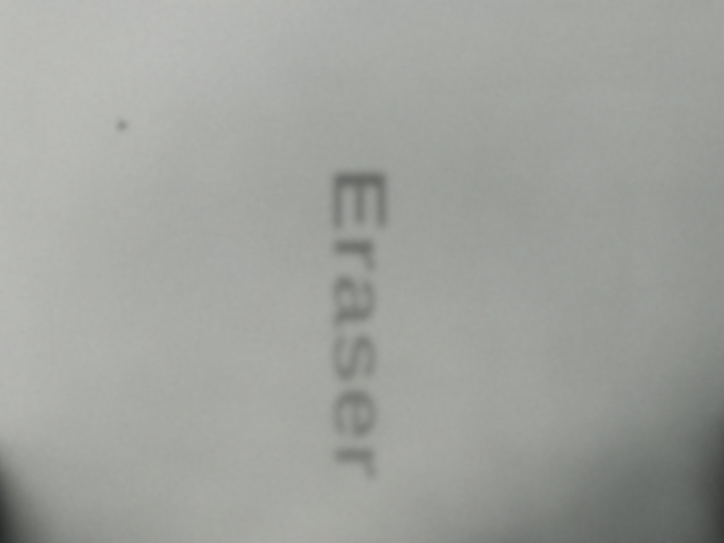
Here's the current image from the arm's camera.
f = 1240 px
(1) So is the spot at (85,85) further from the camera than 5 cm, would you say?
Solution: Yep.
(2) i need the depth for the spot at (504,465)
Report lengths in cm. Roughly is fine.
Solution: 9
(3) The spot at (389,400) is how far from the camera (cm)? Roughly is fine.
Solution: 9
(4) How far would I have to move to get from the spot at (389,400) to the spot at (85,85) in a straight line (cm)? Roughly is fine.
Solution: 3
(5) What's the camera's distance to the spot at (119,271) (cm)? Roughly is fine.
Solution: 9
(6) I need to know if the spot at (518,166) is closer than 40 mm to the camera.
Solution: Nope.
